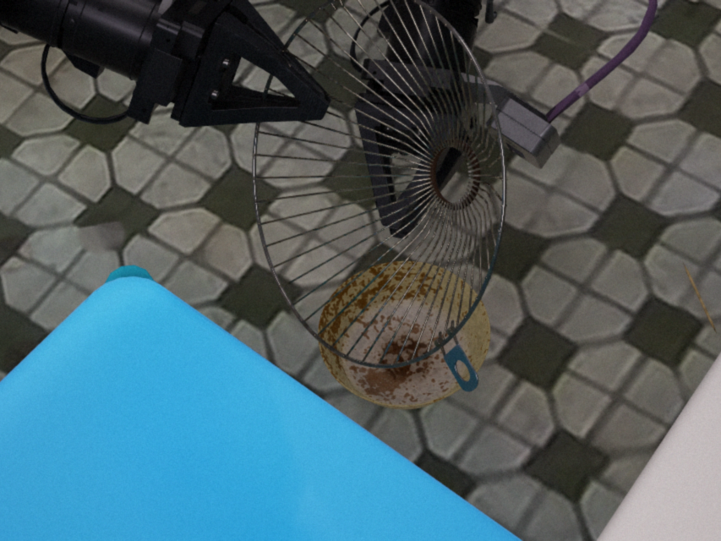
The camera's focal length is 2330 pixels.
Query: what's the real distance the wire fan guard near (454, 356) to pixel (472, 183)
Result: 116 millimetres
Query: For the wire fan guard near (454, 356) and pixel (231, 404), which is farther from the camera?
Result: the wire fan guard near (454, 356)
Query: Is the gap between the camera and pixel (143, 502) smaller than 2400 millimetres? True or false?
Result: true
